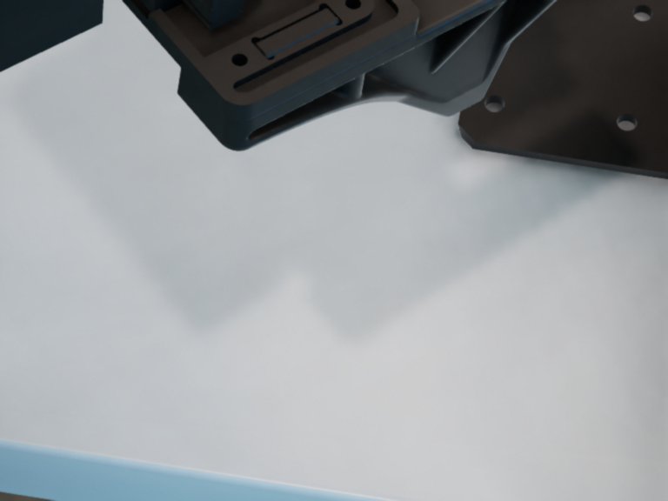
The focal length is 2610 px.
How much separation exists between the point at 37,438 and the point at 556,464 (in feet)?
0.48

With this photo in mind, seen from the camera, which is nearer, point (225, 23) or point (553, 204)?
point (225, 23)

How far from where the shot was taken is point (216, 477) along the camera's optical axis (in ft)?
2.41

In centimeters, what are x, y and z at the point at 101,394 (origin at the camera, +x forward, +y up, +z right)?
(74.5, -4.1, -6.6)

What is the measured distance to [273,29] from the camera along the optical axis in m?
0.55

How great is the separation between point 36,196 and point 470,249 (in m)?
0.13

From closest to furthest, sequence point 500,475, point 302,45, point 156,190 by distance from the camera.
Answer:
point 302,45 < point 500,475 < point 156,190

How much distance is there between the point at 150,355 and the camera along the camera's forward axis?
75.1 centimetres

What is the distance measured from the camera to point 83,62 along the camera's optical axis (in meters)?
0.80

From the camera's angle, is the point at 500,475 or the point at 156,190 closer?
the point at 500,475

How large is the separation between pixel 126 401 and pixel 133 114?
0.10 metres

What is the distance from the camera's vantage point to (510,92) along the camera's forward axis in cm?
78.8

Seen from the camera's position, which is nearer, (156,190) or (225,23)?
(225,23)

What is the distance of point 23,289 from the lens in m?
0.76

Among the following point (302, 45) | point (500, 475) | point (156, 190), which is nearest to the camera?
point (302, 45)

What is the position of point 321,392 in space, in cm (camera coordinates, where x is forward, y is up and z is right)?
(74.5, -4.1, -0.4)

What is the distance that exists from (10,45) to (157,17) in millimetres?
55

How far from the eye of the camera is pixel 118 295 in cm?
76.1

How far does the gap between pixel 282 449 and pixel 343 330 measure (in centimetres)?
4.1

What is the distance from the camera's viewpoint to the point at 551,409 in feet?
2.43

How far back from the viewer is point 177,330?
75.5 cm

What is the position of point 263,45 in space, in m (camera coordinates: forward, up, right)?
(0.550, 0.043, -0.015)

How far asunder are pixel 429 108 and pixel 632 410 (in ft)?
0.47
